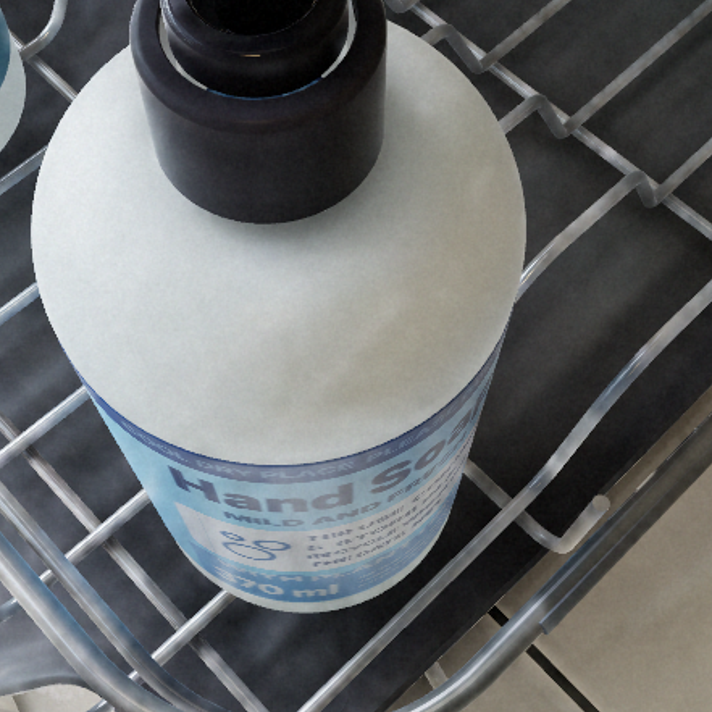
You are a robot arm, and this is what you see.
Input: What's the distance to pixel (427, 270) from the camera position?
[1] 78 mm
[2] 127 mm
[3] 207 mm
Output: 2
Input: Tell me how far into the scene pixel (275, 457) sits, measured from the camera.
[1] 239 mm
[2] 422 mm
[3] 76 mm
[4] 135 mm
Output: 4
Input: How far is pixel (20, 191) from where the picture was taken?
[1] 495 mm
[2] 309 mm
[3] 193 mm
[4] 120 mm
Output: 2
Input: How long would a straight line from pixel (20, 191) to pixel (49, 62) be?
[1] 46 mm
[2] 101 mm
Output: 1
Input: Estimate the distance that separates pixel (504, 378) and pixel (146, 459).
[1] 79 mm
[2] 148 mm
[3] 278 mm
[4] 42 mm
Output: 2
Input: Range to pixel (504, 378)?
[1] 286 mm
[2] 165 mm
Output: 1
